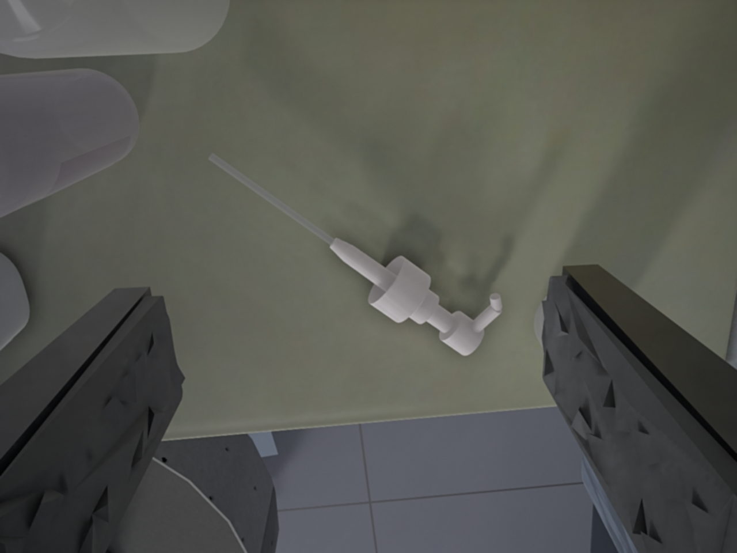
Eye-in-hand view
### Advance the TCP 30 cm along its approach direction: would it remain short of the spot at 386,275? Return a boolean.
false

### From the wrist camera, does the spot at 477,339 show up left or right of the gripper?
right

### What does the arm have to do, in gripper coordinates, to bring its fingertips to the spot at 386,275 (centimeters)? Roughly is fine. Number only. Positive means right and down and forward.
1, 6, 16

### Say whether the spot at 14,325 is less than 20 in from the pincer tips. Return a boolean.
true

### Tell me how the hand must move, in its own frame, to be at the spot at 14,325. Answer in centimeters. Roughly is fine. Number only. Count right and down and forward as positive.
-15, 8, 16

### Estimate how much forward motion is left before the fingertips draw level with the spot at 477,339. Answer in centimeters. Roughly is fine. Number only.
16

